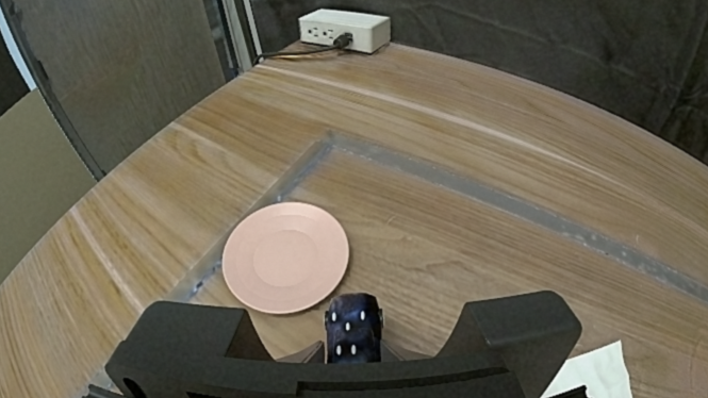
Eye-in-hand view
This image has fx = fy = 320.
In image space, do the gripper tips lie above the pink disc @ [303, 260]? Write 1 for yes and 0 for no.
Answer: 0
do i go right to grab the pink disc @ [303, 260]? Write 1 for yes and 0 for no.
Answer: 0
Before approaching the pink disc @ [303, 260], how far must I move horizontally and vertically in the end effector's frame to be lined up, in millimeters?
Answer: left: 33 mm, down: 10 mm
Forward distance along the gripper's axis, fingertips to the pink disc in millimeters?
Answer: 90 mm
